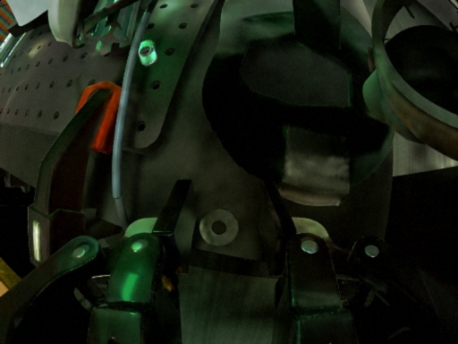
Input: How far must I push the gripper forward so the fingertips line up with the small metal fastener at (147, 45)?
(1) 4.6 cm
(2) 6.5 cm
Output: (1)
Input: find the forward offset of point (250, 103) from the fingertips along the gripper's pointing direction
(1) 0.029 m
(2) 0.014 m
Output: (1)
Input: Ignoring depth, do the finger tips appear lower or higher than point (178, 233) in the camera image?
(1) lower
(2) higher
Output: (2)
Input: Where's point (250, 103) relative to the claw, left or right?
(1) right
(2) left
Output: (1)
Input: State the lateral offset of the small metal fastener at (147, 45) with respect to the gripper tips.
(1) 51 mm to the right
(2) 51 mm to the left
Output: (2)
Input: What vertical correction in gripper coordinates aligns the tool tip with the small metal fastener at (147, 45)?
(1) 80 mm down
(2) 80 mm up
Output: (2)
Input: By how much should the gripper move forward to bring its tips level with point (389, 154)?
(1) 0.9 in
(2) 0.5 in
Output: (1)
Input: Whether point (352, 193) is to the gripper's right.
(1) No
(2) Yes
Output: (2)
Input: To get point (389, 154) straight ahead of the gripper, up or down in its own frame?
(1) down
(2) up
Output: (2)
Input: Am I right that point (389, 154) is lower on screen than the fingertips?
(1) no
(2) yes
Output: (1)
